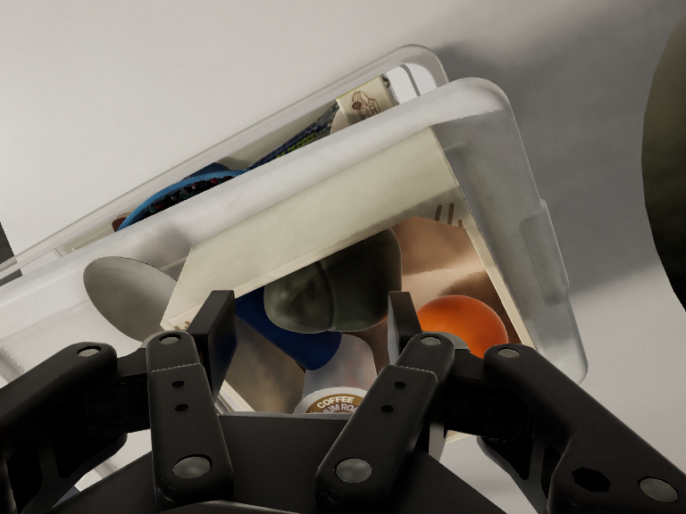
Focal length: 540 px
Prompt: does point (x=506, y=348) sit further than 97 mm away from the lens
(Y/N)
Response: Y

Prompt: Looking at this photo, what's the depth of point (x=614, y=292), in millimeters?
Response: 439 mm

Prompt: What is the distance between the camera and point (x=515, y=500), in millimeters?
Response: 565 mm

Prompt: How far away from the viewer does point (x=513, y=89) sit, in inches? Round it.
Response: 14 in

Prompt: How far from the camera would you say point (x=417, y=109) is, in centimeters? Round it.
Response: 24 cm

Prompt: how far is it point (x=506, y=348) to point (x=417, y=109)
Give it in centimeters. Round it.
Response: 14 cm

